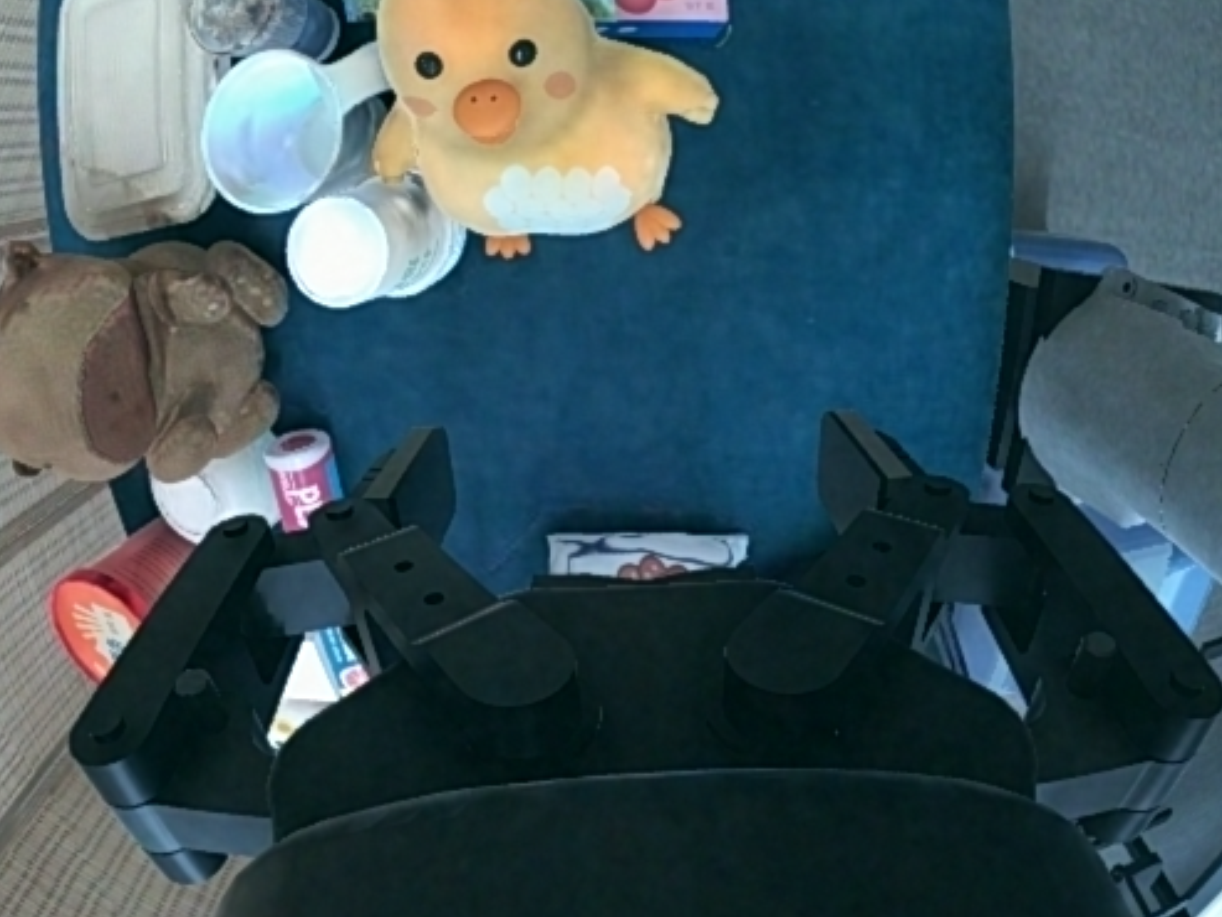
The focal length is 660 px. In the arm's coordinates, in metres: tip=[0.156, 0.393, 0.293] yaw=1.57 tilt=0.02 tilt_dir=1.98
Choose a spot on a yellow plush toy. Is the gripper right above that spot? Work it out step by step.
Yellow plush toy: at (484, 50)
Where the gripper would land: (619, 278)
Error right in the image ~ -0.050 m
Error up in the image ~ 0.116 m
Image right, in the arm's axes = (cos(yaw), sin(yaw)) = (cos(1.57), sin(1.57)) = (0.001, 1.000)
Image up, in the arm's axes = (-sin(yaw), cos(yaw)) = (-1.000, 0.001)
Move = error right * image right + error up * image up = -0.050 * (0.001, 1.000) + 0.116 * (-1.000, 0.001) = (-0.116, -0.050) m
Goal = tip + move = (0.156, 0.393) + (-0.116, -0.050) = (0.040, 0.343) m
Length of the move = sqrt((-0.116)**2 + (-0.050)**2) = 0.126 m
Lined up (within 0.02 m)? 0.126 >= 0.02, so no
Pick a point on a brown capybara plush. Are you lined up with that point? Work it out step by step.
Brown capybara plush: at (90, 335)
Where the gripper would land: (619, 278)
Error right in the image ~ -0.224 m
Error up in the image ~ 0.024 m (measured parallel to the ground, though from here the point appears below the landing spot)
Image right, in the arm's axes = (cos(yaw), sin(yaw)) = (cos(1.57), sin(1.57)) = (0.001, 1.000)
Image up, in the arm's axes = (-sin(yaw), cos(yaw)) = (-1.000, 0.001)
Move = error right * image right + error up * image up = -0.224 * (0.001, 1.000) + 0.024 * (-1.000, 0.001) = (-0.024, -0.224) m
Goal = tip + move = (0.156, 0.393) + (-0.024, -0.224) = (0.132, 0.169) m
Length of the move = sqrt((-0.024)**2 + (-0.224)**2) = 0.225 m
Lined up (within 0.02 m)? 0.225 >= 0.02, so no
